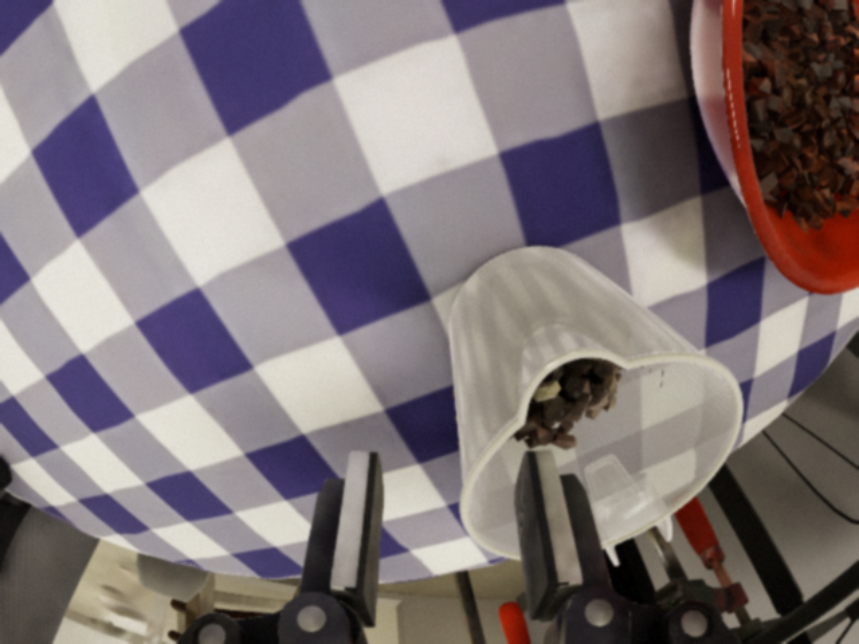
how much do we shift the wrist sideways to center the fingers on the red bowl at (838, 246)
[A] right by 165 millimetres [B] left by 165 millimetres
[A]

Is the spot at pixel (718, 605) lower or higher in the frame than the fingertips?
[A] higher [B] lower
[B]

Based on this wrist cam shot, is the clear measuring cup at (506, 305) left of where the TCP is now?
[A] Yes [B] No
[B]

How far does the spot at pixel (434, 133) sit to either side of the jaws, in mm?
Left by 4 millimetres

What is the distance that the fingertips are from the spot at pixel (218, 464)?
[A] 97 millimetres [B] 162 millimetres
[B]

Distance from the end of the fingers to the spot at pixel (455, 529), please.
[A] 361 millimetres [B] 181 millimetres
[B]

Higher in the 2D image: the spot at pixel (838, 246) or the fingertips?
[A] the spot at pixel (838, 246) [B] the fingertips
[A]

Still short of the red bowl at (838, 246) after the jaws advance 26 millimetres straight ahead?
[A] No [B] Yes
[B]

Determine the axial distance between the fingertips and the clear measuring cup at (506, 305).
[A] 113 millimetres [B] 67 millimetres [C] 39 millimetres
[C]

